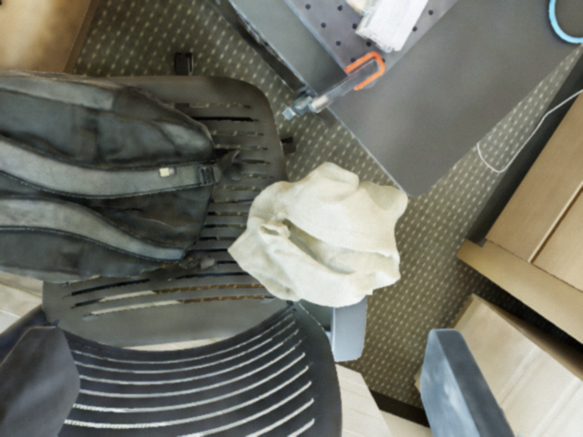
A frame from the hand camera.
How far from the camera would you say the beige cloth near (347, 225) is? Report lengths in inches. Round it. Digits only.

23

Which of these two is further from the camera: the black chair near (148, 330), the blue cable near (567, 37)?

black chair

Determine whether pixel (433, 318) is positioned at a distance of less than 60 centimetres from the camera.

no

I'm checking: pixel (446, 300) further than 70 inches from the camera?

no

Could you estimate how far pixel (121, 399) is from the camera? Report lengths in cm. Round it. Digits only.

62

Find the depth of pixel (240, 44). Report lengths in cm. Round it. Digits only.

111

